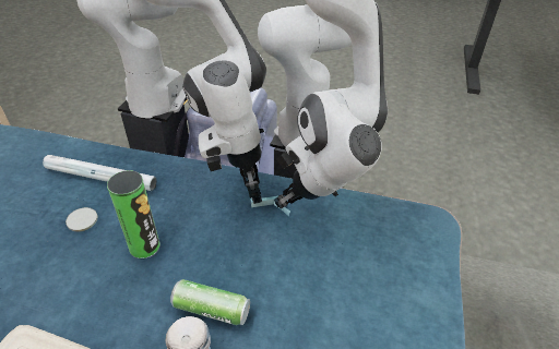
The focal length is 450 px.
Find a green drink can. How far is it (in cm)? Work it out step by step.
Location: (227, 301)
Opposite edges: (172, 291), (248, 312)
Size in the image = sqrt((248 - 172)^2 + (312 - 291)^2) = 79 px
Real size: about 15.3 cm
Depth = focal length * real size / size in the image = 450 * 15.3 / 79 = 87.2 cm
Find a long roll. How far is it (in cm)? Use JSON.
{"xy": [81, 169], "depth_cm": 115.2}
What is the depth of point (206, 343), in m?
0.771
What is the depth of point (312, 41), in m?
1.034
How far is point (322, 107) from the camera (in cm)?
80.7
